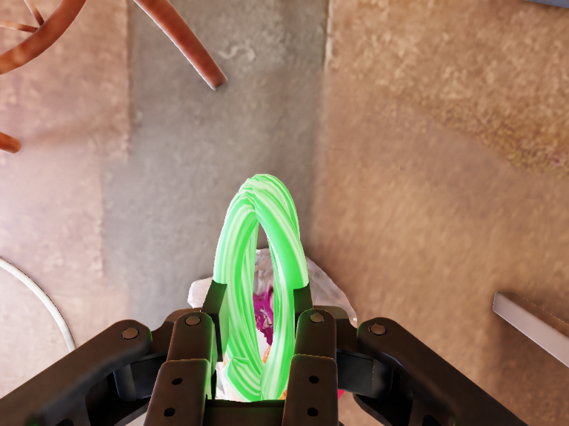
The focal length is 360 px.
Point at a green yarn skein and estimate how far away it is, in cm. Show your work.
Location: (251, 201)
Opposite edges: (227, 290), (308, 282)
Apparent size = sqrt((308 - 227)**2 + (290 - 282)**2) = 81 px
True size ~ 3.2 cm
Distance from the camera = focal length * true size / apparent size = 360 * 3.2 / 81 = 14.2 cm
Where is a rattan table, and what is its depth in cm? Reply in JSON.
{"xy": [44, 39], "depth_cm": 27.9}
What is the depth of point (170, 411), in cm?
7.9
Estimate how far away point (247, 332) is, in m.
0.151
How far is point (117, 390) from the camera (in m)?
0.114
